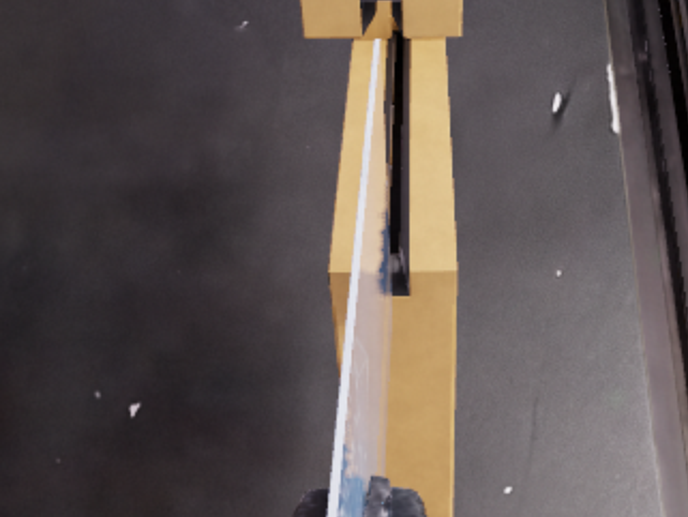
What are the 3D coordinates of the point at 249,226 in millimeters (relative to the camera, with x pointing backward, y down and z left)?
(-452, -15, 44)

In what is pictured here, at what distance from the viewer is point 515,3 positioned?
0.52m

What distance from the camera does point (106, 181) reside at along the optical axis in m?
0.47

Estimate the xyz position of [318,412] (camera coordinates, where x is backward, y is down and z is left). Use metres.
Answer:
(-0.401, 0.067, 0.010)

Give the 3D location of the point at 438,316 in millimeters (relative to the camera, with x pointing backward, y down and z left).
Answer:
(-179, 11, -18)

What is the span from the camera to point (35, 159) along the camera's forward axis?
479 millimetres

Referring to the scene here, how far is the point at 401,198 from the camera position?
0.19 metres

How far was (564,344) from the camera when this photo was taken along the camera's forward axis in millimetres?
410

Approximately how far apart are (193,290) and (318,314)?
2.31 inches

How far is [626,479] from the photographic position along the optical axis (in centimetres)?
37.7

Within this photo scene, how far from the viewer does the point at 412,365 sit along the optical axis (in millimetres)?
188

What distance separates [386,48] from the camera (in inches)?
9.45

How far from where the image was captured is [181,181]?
46.7 centimetres
